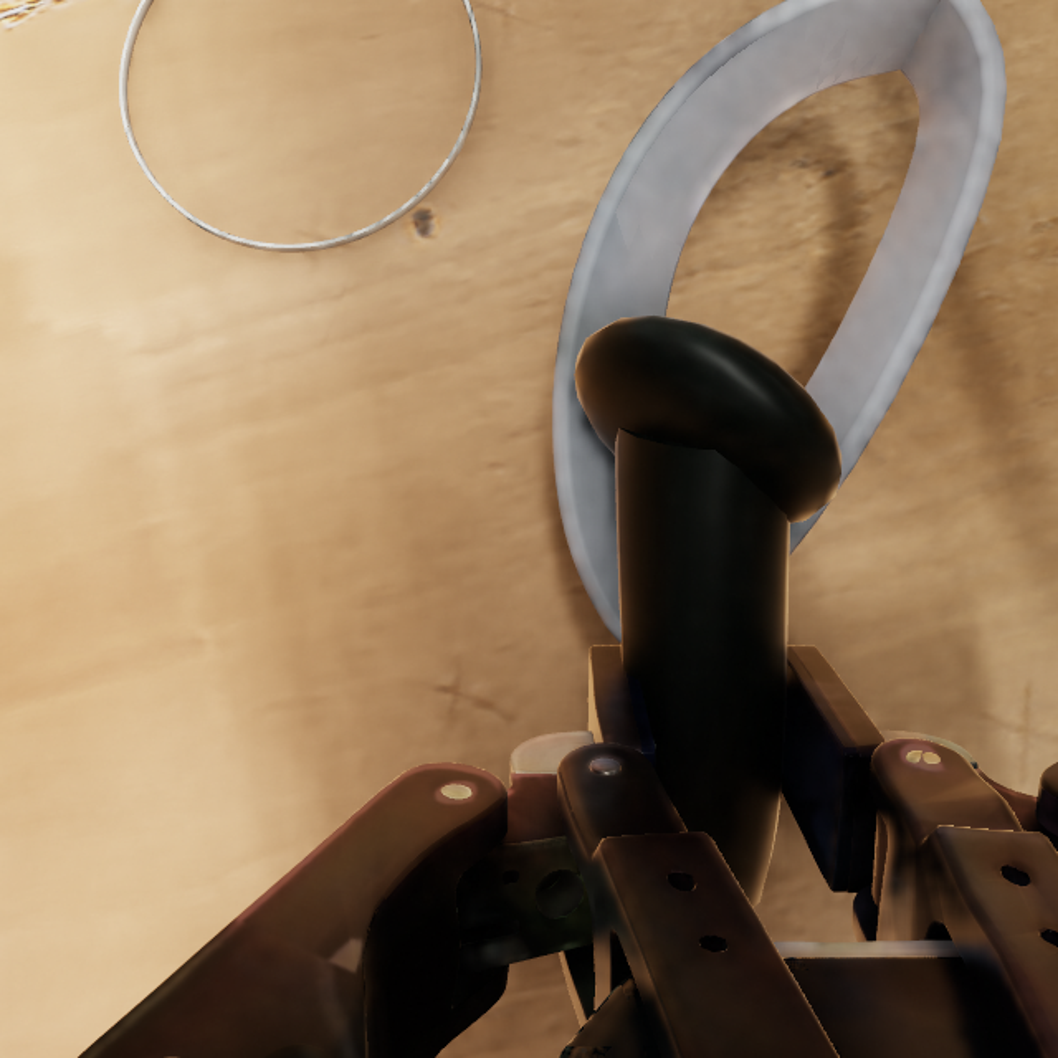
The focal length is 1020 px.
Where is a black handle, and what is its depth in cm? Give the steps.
Position in the image: (638, 402)
Endpoints: (555, 354), (862, 452)
Size in pixels = √((862 - 555)² + (452 - 354)²) = 322 px
True size ≈ 4.9 cm
Distance = focal length × true size / size in pixels = 1020 × 4.9 / 322 = 15.5 cm
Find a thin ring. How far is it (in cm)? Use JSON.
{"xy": [123, 81], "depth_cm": 22.4}
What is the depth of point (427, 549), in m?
0.212
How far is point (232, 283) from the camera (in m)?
0.221
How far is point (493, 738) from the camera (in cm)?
20.7
